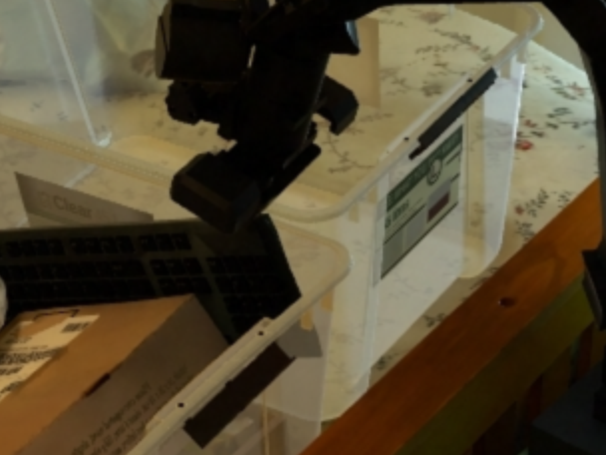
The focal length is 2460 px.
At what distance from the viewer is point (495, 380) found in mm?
2150

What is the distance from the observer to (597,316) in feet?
6.717

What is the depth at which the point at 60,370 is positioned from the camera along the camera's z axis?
2066 millimetres

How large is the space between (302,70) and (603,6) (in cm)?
23.0

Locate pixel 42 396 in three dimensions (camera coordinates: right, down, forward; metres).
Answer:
(-0.214, 0.138, 2.016)

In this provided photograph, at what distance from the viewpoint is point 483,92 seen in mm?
2174

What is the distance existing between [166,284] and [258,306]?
0.315ft

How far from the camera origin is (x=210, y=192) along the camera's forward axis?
6.169 ft

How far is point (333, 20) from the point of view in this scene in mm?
1833

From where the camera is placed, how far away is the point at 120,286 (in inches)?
84.21

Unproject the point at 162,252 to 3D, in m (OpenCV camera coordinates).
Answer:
(-0.119, 0.021, 2.086)

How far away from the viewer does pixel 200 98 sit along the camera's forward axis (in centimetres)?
191.6

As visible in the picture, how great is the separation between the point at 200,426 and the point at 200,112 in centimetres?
24.8

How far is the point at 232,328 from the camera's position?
2.087 m

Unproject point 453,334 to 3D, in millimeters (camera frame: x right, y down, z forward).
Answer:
(131, 93, 2144)
